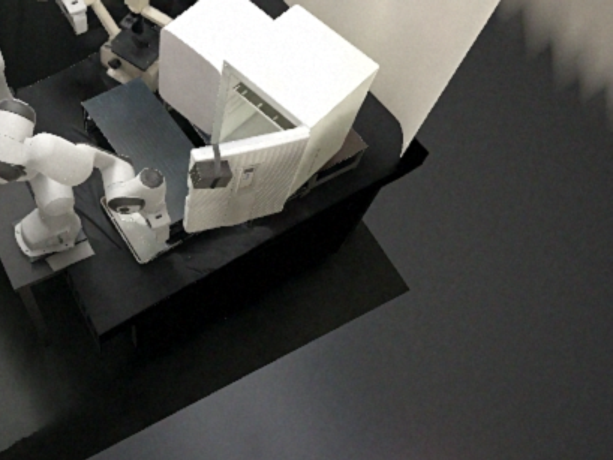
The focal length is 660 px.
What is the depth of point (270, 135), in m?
1.814
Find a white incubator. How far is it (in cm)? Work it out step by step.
Pixel: (281, 93)
Edges: (224, 226), (320, 22)
Size in pixels = √((320 - 224)² + (226 - 22)²) = 225 px
Real size ≈ 69.8 cm
Depth = focal length × real size / size in pixels = 660 × 69.8 / 225 = 204.7 cm
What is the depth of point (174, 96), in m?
2.333
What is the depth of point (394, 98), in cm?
264.4
